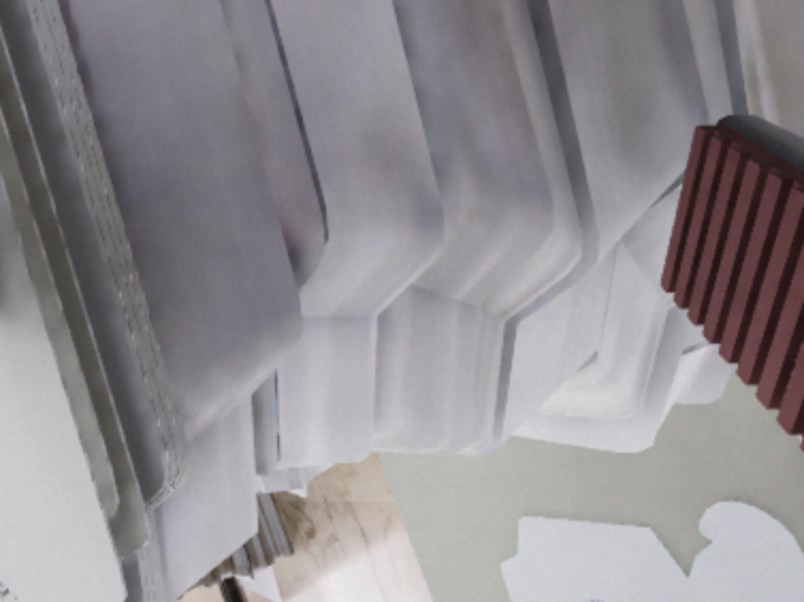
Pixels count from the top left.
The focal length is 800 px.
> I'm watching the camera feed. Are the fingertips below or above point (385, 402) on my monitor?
Above.
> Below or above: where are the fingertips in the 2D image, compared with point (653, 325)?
Above.
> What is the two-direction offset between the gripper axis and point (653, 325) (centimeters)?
7.0cm to the right and 4.5cm down.
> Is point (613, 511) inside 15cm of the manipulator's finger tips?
No
